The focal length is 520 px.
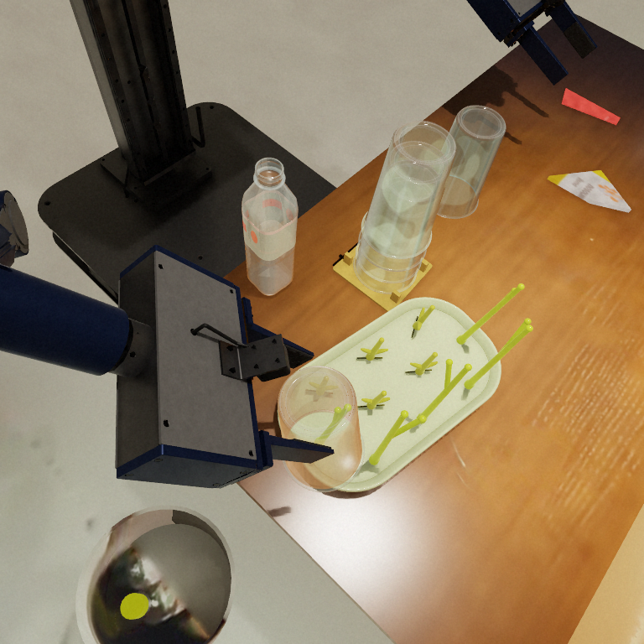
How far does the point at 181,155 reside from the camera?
3.632 ft

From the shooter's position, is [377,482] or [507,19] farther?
[507,19]

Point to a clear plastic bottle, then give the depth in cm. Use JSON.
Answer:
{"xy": [270, 259], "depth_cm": 64.3}

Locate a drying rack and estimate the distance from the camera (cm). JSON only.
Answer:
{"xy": [450, 355], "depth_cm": 67.8}

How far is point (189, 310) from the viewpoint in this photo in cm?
36.1

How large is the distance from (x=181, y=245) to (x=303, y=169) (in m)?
0.338

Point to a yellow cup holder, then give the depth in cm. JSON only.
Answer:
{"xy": [397, 297], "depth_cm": 72.2}

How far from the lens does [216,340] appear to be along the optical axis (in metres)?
0.370

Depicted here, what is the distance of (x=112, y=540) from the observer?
0.895m

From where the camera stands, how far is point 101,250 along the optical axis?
104.0 cm

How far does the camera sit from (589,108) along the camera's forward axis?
983mm

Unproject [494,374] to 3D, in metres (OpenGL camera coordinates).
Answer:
(0.223, -0.068, -0.668)

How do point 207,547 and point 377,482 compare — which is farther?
point 207,547

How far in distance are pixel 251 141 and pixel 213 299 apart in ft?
3.059

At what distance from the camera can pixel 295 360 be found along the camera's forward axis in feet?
1.587

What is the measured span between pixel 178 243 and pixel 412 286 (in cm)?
54.0

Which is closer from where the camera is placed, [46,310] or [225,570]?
[46,310]

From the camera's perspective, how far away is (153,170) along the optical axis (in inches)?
42.52

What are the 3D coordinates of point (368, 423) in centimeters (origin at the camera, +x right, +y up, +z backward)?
(5.6, -12.3, -62.4)

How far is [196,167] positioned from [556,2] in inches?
29.35
